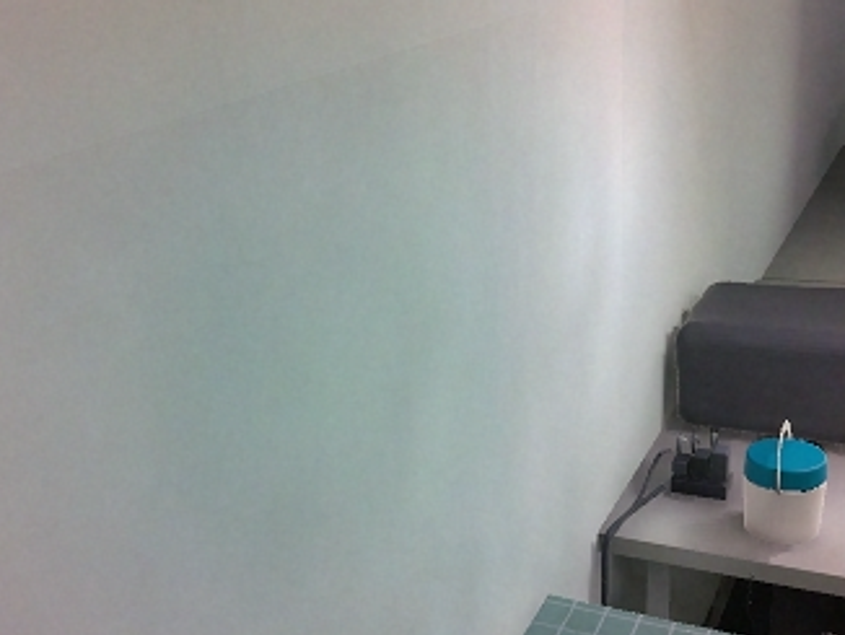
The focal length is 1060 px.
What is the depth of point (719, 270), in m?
2.046
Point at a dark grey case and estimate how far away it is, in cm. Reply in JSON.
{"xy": [835, 392], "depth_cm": 161.2}
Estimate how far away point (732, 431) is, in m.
1.747
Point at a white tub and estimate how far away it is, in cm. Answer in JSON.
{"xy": [797, 467], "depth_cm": 139.1}
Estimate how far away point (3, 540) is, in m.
0.538
